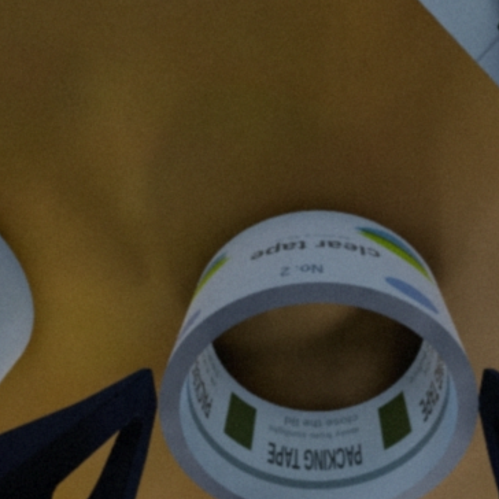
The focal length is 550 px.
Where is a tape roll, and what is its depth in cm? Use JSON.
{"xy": [276, 262], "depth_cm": 14.2}
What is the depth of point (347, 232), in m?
0.157
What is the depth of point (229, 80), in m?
0.152
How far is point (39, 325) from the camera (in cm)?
19.1
